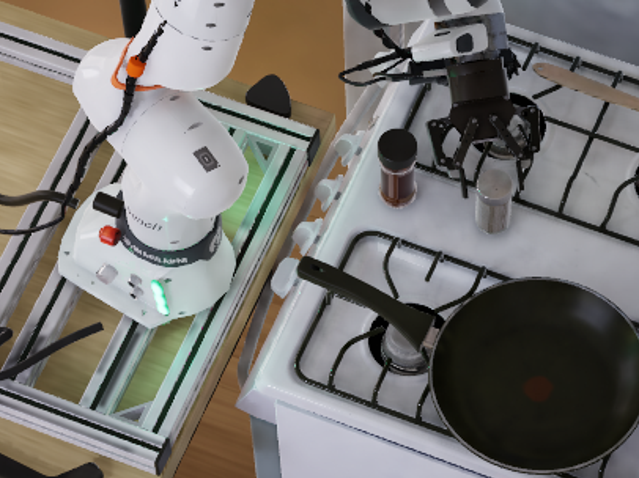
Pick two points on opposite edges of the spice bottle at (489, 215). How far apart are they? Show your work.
True size ≈ 4.4 cm
Endpoints: (475, 215), (511, 215)
Size in the image = 511 - 475 = 36 px
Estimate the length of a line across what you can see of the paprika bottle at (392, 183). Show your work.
True size ≈ 4.5 cm
Endpoints: (379, 183), (415, 183)
Size in the image = 415 - 379 = 36 px
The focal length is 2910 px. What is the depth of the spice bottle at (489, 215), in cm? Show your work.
Depth = focal length * true size / size in the image = 2910 * 4.4 / 36 = 355.7 cm
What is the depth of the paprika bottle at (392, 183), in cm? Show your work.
Depth = focal length * true size / size in the image = 2910 * 4.5 / 36 = 363.8 cm
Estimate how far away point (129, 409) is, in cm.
359.4
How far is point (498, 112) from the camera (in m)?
3.630
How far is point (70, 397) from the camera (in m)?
3.644
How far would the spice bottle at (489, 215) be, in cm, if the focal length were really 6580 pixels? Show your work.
Depth = focal length * true size / size in the image = 6580 * 4.4 / 36 = 804.2 cm
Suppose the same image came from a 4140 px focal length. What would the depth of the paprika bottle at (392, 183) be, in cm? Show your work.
Depth = focal length * true size / size in the image = 4140 * 4.5 / 36 = 517.5 cm
